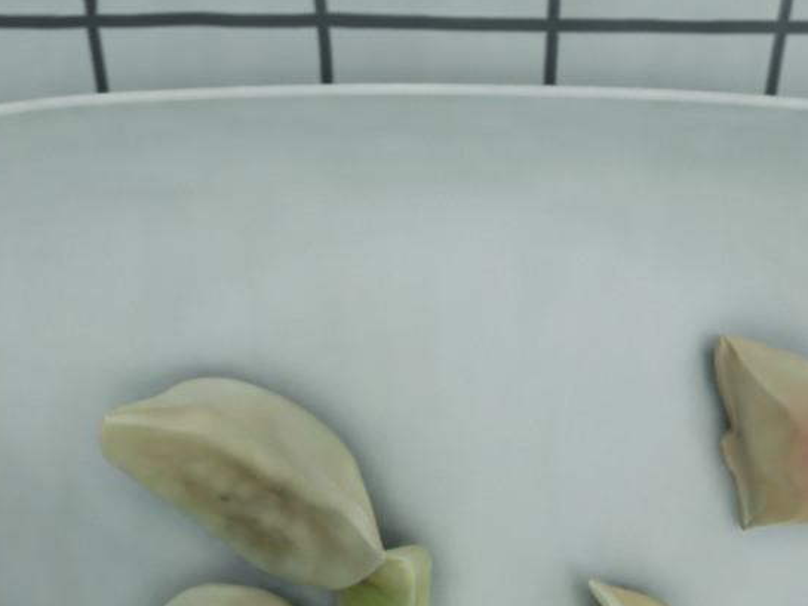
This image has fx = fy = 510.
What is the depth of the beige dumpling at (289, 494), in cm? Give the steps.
Actual size ≈ 5.3 cm
Opposite edges: (151, 397), (385, 562)
Size in pixels = sqrt((385 - 151)^2 + (562 - 397)^2) = 286 px
Distance = focal length * actual size / size in pixels = 510 * 5.3 / 286 = 9.5 cm
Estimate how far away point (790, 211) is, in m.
0.100
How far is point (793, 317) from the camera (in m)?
0.111
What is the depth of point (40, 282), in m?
0.105
